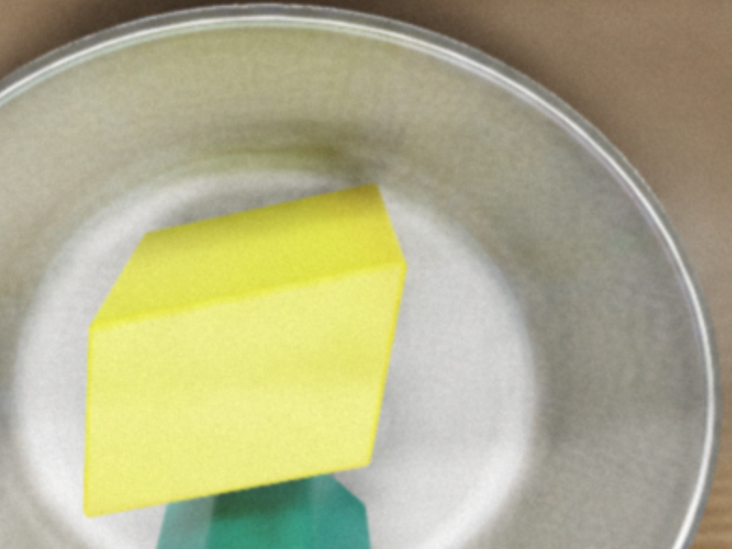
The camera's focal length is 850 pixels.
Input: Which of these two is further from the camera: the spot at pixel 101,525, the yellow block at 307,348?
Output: the spot at pixel 101,525
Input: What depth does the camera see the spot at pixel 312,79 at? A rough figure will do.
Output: 12 cm
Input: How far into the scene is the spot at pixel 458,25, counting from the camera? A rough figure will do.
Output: 13 cm
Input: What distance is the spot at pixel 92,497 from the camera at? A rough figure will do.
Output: 11 cm
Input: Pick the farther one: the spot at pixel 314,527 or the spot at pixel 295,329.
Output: the spot at pixel 314,527
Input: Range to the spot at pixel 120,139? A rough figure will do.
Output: 12 cm
